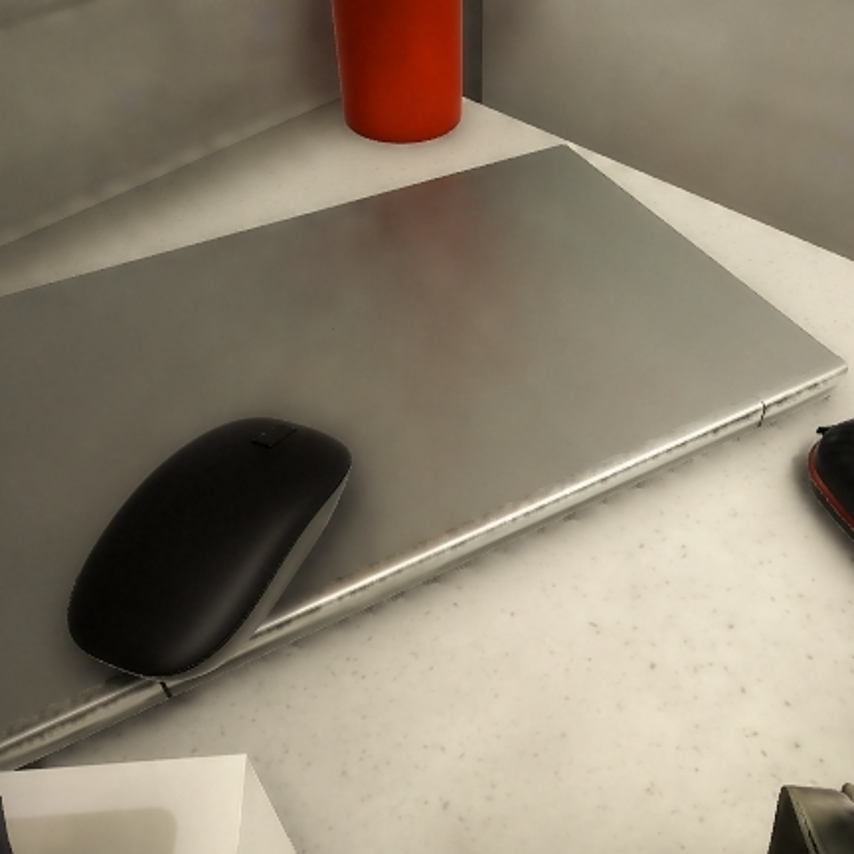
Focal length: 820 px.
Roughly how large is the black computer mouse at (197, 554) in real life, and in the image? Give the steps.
True size ≈ 10.3 cm
Edges: (120, 670), (286, 421)
Size in the image = √((286 − 120)² + (670 − 421)²) = 299 px
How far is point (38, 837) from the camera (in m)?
0.161
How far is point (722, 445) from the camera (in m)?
0.357
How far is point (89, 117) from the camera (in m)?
0.459
